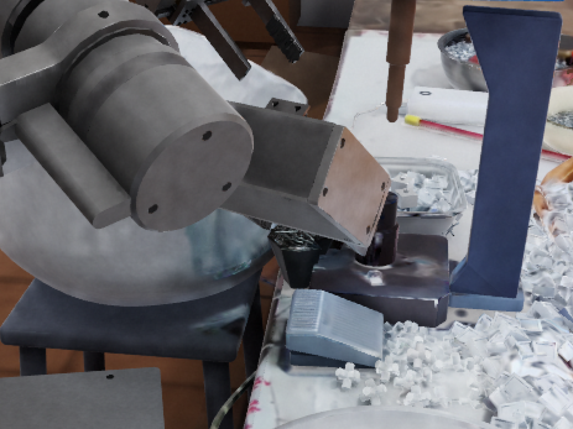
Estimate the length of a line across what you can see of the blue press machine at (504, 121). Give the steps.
Real size ≈ 24.8 cm
Edges: (491, 296), (513, 8)
Apparent size = sqrt((513 - 491)^2 + (296 - 8)^2) = 289 px
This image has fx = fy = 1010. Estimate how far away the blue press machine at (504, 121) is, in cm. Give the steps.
Depth = focal length * real size / apparent size = 1010 * 24.8 / 289 = 86.7 cm
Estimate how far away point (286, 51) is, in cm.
103.9
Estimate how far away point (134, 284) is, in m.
1.25
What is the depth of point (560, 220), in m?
1.00
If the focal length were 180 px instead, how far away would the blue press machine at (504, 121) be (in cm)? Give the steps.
Depth = focal length * real size / apparent size = 180 * 24.8 / 289 = 15.4 cm
